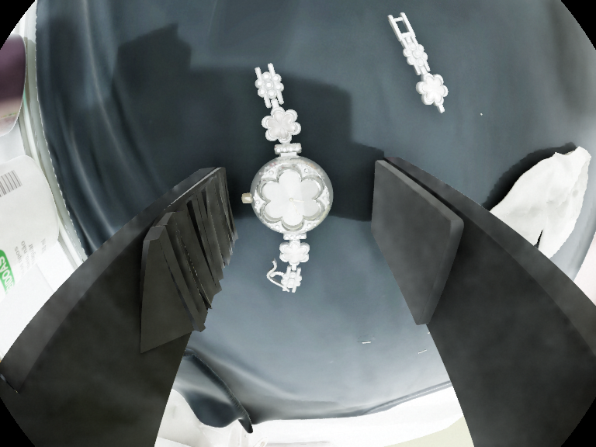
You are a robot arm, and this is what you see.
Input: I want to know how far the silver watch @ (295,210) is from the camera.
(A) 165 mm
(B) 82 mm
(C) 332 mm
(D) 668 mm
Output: B
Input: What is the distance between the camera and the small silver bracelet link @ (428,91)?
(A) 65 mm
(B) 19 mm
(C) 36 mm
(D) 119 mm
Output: A
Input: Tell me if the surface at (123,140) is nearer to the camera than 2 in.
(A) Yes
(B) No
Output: B
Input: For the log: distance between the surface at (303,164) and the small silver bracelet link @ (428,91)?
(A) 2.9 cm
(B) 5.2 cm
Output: B
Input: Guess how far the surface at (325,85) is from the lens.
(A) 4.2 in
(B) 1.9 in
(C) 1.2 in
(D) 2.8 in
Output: D
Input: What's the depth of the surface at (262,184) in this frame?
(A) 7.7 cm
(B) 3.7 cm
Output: A
